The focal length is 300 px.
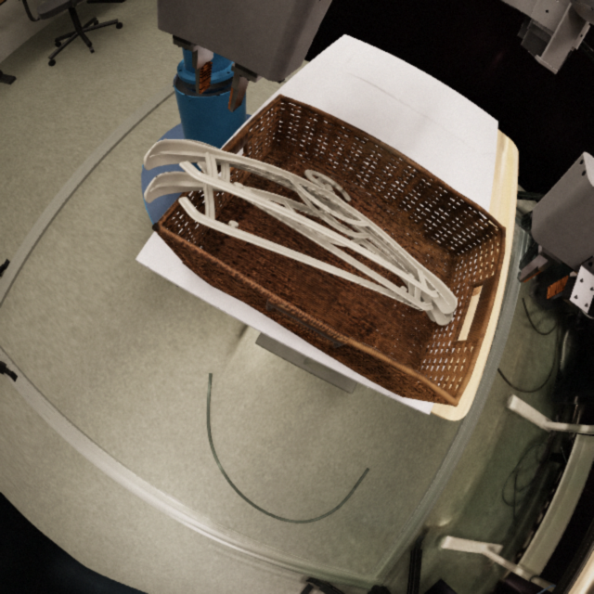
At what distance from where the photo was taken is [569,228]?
165 millimetres

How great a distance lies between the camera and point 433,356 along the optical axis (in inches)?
15.08

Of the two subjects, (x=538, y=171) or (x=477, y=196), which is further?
(x=538, y=171)

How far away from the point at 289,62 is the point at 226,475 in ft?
3.602

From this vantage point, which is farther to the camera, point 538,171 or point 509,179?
point 538,171

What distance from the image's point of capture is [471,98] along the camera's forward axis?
117.6 cm

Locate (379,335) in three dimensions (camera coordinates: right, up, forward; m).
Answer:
(0.115, -0.054, 0.408)

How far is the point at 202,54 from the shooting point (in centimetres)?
20.5

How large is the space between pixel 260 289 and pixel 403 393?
257mm

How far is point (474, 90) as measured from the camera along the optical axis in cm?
111.7

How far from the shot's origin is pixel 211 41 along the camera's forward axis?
17.0cm

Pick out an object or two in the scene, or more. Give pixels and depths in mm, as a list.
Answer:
- plastic hanger [445, 301]: 385 mm

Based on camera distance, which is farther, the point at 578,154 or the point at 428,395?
the point at 578,154

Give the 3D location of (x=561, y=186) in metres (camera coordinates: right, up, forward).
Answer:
(0.213, 0.089, 0.164)

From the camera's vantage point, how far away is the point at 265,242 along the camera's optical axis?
0.304m

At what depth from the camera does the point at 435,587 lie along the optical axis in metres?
0.832

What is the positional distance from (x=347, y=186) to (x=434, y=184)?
0.492 feet

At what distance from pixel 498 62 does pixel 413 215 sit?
53.00 inches
